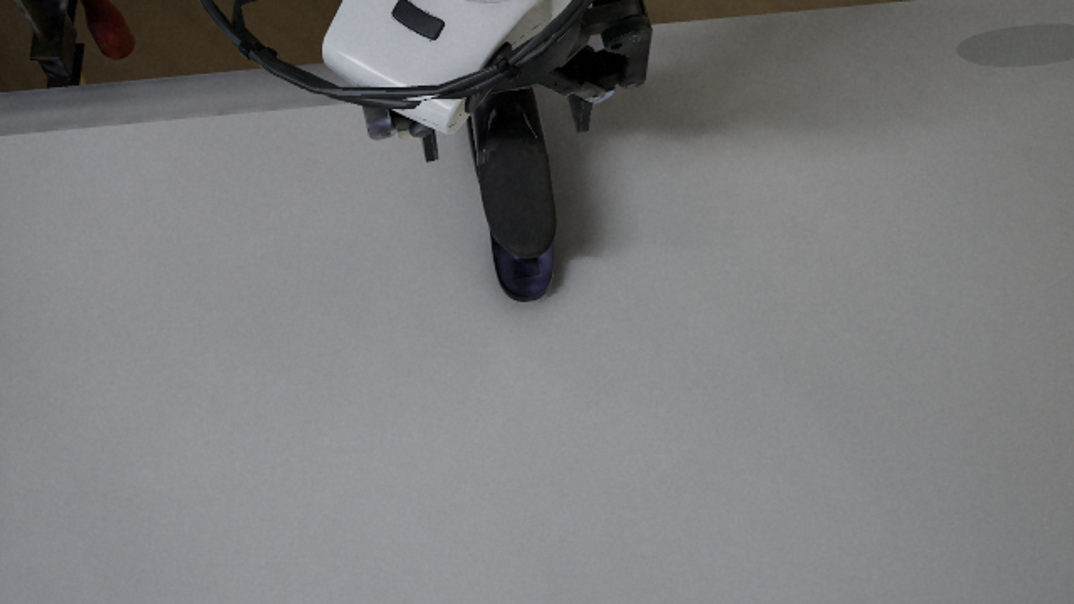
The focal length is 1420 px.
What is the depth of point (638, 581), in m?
0.76
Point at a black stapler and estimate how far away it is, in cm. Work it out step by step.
Location: (531, 245)
Edges: (483, 203), (551, 189)
Size in the image = sqrt((551 - 483)^2 + (203 - 189)^2) = 69 px
Physical size ≈ 3.8 cm
Depth = focal length * physical size / size in the image = 1420 * 3.8 / 69 = 78.2 cm
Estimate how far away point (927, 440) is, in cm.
78.6
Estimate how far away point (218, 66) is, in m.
1.68
